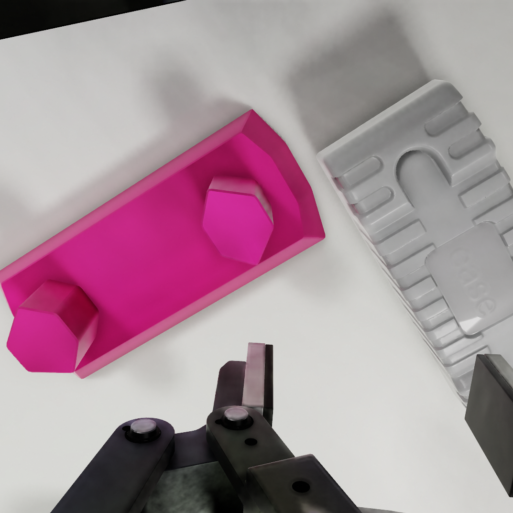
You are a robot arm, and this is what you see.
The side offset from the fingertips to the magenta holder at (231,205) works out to 4.4 cm left.
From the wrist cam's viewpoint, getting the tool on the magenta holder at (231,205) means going up.
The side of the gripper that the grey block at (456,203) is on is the right.
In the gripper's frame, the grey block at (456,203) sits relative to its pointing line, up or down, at 4.0 cm up.
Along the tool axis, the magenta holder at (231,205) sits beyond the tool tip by 5.5 cm.
